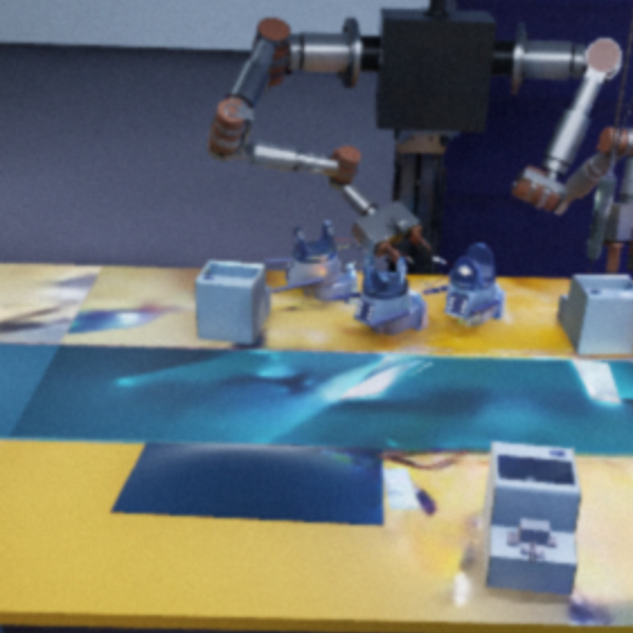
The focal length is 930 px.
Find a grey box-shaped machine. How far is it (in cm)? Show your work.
Location: (611, 307)
Opposite edges: (600, 274), (600, 353)
Apparent size = 353 - 274 = 79 px
Actual size ≈ 18.0 cm
Depth = focal length × actual size / apparent size = 930 × 18.0 / 79 = 211.9 cm
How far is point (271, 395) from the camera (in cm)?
185.4
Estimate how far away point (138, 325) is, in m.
2.096
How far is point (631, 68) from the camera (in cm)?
281.6
